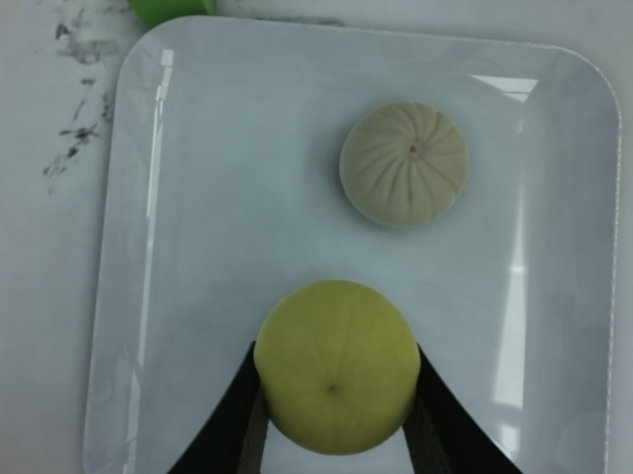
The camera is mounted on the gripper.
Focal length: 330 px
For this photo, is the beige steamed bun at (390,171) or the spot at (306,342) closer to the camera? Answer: That's the spot at (306,342).
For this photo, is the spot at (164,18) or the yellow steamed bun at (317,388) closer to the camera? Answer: That's the yellow steamed bun at (317,388).
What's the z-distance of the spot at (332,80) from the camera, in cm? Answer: The depth is 16.0 cm.
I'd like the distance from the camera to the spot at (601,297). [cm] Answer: 14.8 cm or so.
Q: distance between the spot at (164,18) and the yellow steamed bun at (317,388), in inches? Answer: Looks like 6.8 in.
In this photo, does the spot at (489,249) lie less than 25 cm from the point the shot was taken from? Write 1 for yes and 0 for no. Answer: 1
